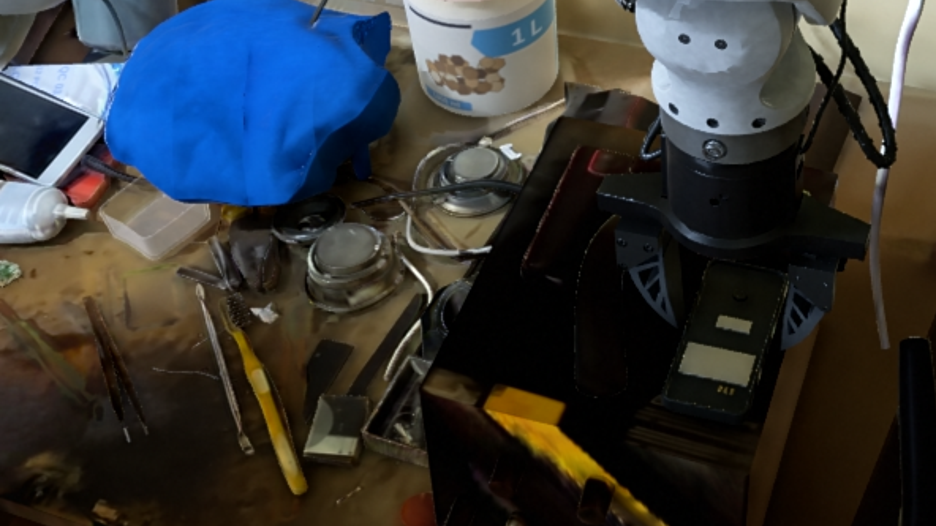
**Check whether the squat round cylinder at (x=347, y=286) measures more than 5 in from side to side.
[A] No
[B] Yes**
A

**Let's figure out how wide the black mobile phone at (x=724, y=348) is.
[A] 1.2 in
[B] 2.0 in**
B

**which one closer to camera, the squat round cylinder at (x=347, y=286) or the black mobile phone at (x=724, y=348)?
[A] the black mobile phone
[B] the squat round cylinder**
A

